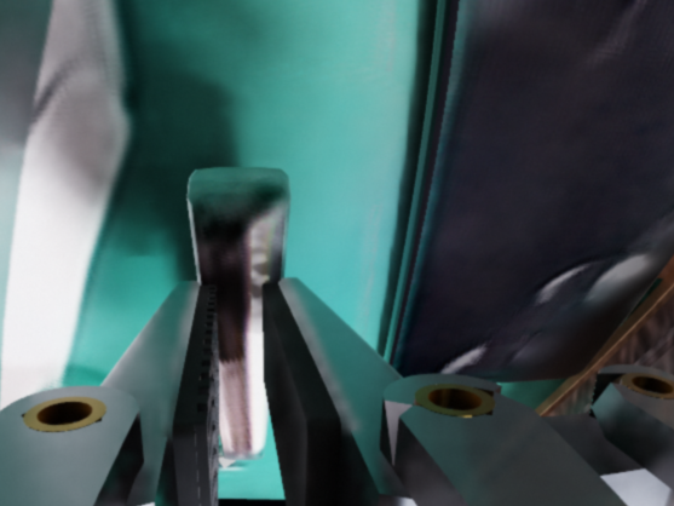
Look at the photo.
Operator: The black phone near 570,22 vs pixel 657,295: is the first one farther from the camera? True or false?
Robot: False.
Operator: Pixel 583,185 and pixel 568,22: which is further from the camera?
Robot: Pixel 583,185.
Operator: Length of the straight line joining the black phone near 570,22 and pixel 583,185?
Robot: 4.2cm.
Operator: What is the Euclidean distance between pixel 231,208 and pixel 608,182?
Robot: 8.2cm.
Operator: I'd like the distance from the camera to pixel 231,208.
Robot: 9.0cm.
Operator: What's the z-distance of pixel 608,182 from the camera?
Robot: 11.6cm.
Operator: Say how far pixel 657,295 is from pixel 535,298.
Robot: 4.7cm.
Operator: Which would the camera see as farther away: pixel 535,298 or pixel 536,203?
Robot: Pixel 535,298.
